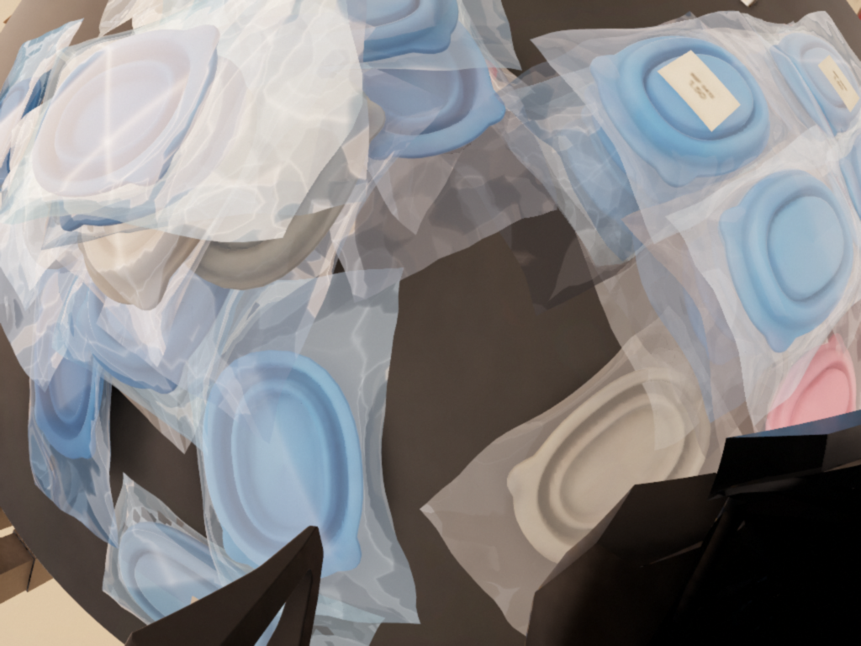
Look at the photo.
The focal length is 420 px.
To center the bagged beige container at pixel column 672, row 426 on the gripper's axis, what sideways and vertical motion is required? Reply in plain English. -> To center the bagged beige container at pixel column 672, row 426 on the tool axis, the gripper moves 0.132 m to the right and 0.019 m down.
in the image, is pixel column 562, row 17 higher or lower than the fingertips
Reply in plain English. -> Pixel column 562, row 17 is higher in the image.
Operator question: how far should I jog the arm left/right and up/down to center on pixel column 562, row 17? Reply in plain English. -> 0.092 m to the right and 0.262 m up, roughly.
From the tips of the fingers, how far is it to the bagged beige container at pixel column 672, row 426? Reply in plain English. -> 0.162 m in a straight line.
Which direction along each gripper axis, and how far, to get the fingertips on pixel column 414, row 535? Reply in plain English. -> Measured from the fingertips in gripper coordinates, pixel column 414, row 535 lies 0.023 m to the left, 0.082 m down and 0.083 m forward.
